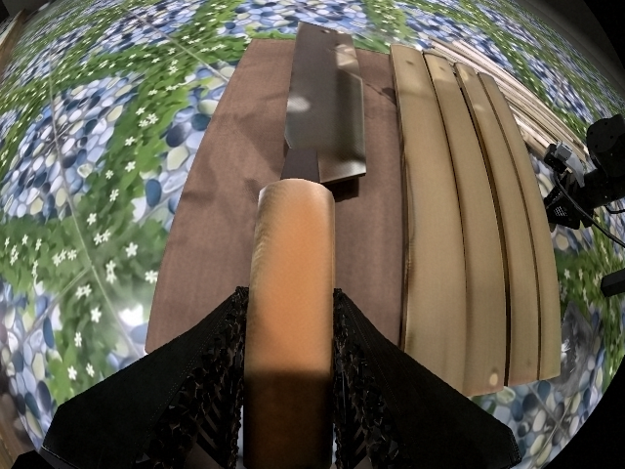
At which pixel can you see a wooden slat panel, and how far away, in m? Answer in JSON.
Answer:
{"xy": [491, 316], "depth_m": 0.108}

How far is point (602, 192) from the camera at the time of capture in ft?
0.76

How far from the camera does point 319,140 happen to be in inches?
5.19

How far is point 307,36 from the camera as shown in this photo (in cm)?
18.9

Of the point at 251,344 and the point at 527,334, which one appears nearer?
the point at 251,344

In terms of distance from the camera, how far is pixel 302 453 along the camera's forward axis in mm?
64

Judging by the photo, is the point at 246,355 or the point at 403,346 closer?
the point at 246,355

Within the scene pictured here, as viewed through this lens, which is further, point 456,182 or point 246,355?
point 456,182

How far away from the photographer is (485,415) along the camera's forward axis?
32 millimetres

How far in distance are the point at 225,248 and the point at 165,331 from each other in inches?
1.92

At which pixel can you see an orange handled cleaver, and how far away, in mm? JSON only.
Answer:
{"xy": [289, 377], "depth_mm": 73}

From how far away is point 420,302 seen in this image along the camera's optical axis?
0.359 ft

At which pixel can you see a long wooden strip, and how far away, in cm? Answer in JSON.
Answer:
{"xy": [558, 135], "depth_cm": 55.8}

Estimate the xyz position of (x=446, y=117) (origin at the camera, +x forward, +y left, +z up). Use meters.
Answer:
(0.154, -0.089, 0.077)

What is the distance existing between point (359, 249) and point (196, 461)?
0.11 meters

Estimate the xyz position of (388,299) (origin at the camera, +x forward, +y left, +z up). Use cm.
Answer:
(12.0, -3.5, -3.0)

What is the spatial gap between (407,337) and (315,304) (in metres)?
0.05

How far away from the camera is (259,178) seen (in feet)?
0.45

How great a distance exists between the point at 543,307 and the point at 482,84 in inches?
7.47

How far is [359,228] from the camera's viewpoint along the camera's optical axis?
13.2 centimetres
